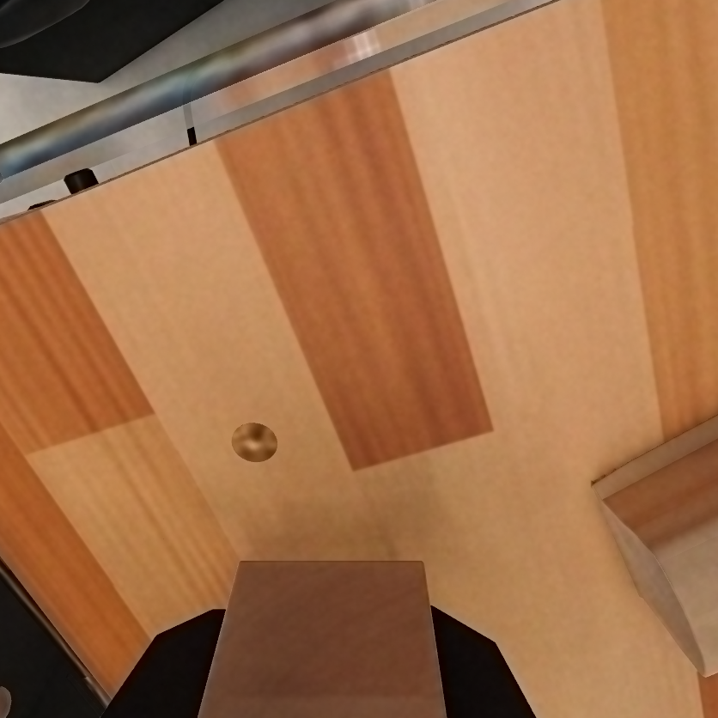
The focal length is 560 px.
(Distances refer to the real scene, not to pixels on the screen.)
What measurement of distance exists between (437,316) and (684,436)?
0.054 m

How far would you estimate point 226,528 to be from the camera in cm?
11.8

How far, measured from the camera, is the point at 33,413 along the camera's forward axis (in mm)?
108

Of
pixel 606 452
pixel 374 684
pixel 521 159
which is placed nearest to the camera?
pixel 374 684

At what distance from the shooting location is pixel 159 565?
4.82 inches

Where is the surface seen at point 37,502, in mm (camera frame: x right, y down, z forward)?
(-66, 30, 116)

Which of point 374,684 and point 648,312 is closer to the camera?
point 374,684

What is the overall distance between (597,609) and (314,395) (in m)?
0.082

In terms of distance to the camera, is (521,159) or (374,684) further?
(521,159)

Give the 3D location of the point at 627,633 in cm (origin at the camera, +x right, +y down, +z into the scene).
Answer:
(6.2, 6.3, 13.0)

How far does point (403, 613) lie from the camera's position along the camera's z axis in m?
0.078

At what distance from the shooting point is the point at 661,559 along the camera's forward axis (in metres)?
0.092

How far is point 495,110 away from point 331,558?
0.092 meters

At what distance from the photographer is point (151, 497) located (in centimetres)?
11.5

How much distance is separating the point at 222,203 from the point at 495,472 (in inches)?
2.82

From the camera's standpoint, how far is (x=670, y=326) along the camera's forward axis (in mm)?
100

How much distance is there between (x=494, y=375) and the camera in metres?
0.104

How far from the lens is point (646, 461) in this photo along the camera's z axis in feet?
0.357

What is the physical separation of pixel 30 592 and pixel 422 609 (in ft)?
0.318

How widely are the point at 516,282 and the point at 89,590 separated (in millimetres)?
113

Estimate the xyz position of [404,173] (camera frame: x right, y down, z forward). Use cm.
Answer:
(0.7, -2.9, 9.0)

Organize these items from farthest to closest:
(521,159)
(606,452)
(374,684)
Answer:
(606,452) > (521,159) > (374,684)
